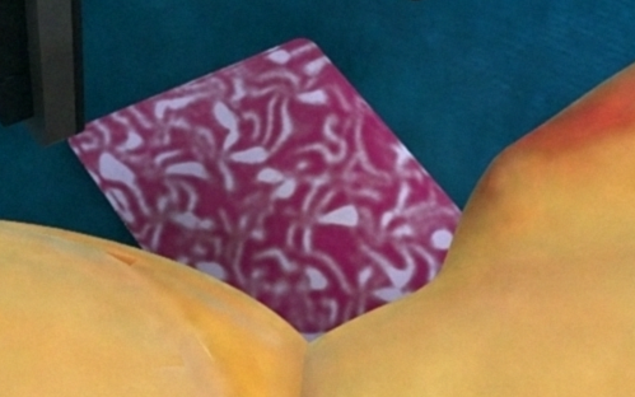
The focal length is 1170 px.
**What depth would a depth sensor at the camera report for the spot at <26, 262>, in mm?**
102 millimeters

**Find which of the spot at <465, 224> and the spot at <587, 326> lies farther from the camera.**
the spot at <465, 224>

**Need depth of the spot at <508, 191> from the camera. I need it in mm.**
131 millimeters

**Looking at this photo, what's the depth of the spot at <294, 302>, in mm?**
209 millimeters

**Find the distance between the spot at <565, 332> and the camera. I need it in mm.**
100 millimeters

**Need depth of the spot at <214, 98> from the camera. I need it in mm.**
235 millimeters

**What is the Euclidean distance between the spot at <294, 302> and the spot at <26, 262>, in mm?**
110 millimeters

